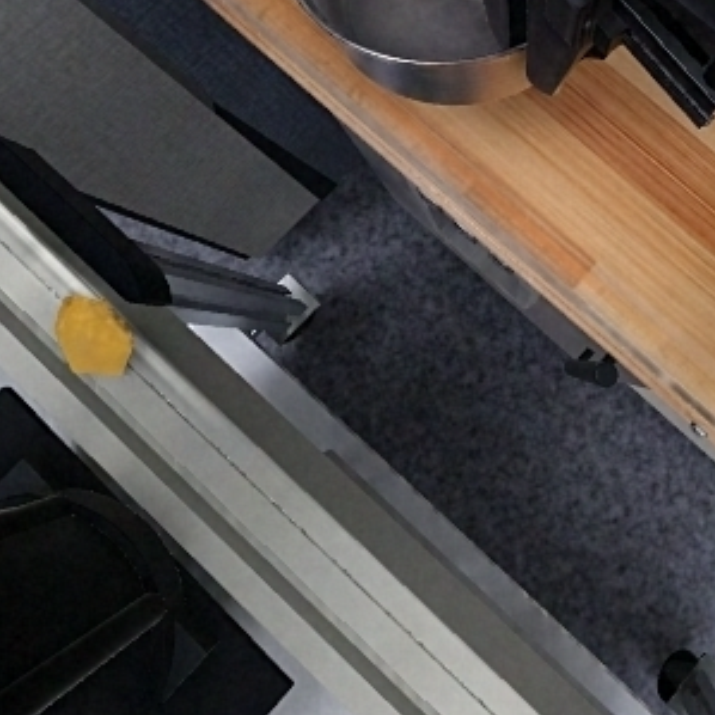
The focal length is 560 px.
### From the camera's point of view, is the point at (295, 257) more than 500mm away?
yes

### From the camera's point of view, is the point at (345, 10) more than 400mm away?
no

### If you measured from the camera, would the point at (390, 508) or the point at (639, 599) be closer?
the point at (390, 508)

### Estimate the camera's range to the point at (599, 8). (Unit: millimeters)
around 91mm

